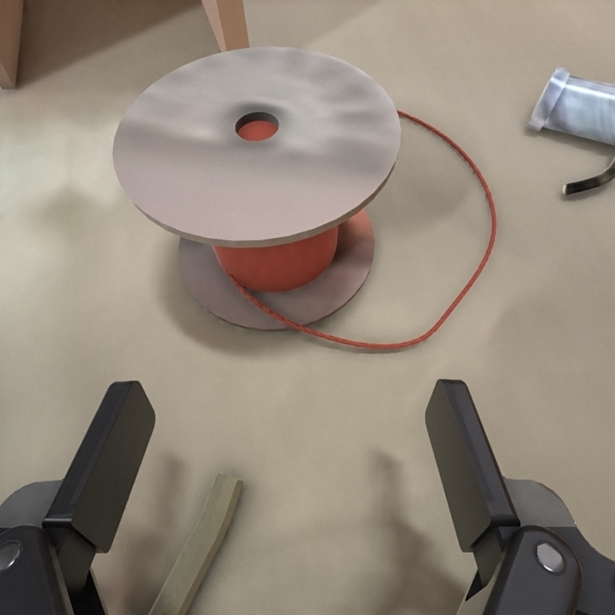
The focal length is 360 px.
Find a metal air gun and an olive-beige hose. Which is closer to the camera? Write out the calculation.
Metal air gun: at (575, 95), depth ≈ 22.8 cm
Olive-beige hose: at (190, 574), depth ≈ 13.1 cm
Depths: 13.1 < 22.8
Closer: olive-beige hose
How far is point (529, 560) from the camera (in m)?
0.07
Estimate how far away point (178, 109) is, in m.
0.15
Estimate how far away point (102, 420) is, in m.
0.09
